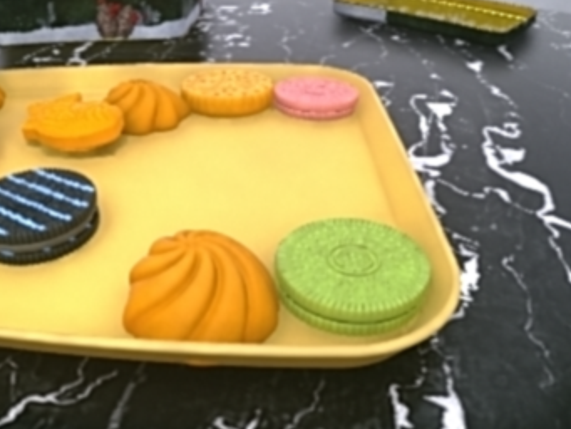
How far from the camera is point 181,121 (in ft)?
0.883

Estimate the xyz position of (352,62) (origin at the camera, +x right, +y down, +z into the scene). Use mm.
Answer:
(48, -104, 379)

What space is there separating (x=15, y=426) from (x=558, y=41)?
552mm

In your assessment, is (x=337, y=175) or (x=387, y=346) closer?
(x=387, y=346)

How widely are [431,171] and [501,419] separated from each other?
0.434ft

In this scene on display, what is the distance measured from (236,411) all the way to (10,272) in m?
0.087

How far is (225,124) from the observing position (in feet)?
0.875

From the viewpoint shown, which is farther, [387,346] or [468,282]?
[468,282]

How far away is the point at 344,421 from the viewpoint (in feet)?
0.416

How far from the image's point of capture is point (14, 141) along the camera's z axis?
0.246 metres

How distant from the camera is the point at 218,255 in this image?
14.5 cm

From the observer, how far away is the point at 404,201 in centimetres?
19.4

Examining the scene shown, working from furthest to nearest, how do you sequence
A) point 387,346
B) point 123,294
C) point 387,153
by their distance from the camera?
point 387,153
point 123,294
point 387,346

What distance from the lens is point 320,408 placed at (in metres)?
0.130

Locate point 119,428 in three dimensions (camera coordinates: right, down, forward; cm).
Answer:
(-3.7, 5.0, 12.1)

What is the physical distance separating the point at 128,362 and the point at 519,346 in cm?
10.8

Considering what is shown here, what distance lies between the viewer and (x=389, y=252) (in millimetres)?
165
